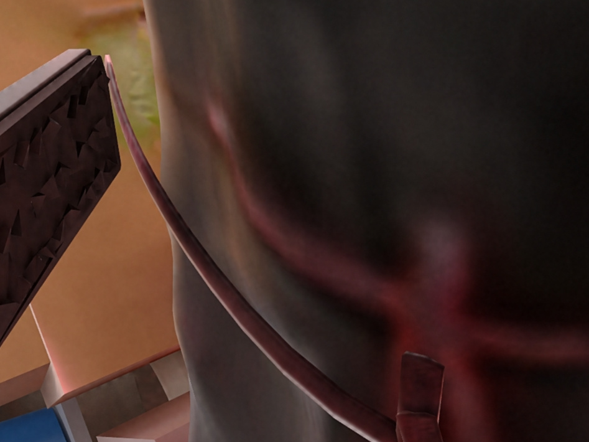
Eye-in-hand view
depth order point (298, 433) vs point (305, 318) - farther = point (298, 433)
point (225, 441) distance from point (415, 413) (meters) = 0.103
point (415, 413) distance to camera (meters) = 0.063
